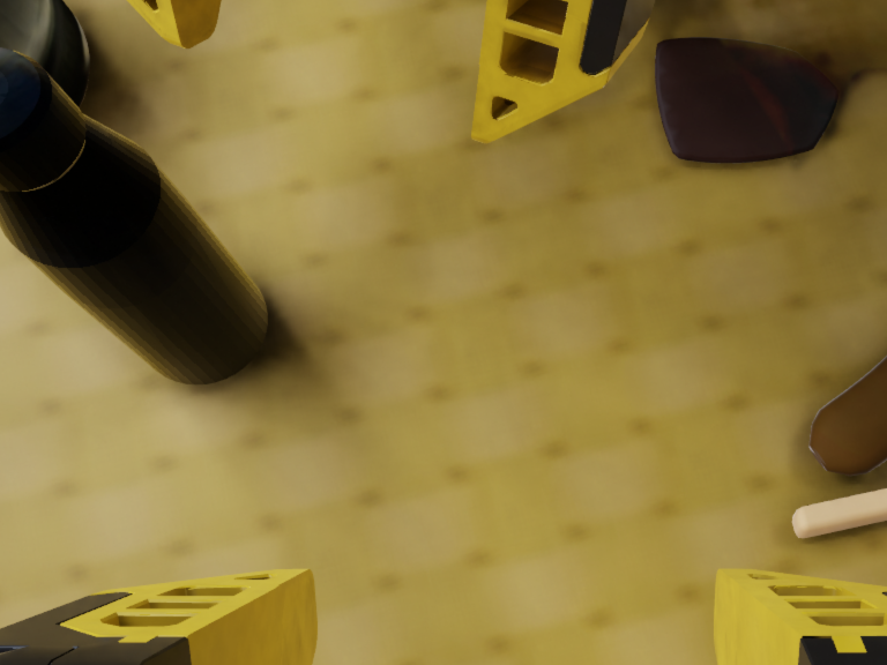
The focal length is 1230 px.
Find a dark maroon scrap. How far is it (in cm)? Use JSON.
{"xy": [736, 90], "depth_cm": 33.7}
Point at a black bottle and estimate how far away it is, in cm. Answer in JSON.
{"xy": [113, 239], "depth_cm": 24.3}
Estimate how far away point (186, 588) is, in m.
0.187
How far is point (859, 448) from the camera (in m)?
0.303
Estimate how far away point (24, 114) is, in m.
0.212
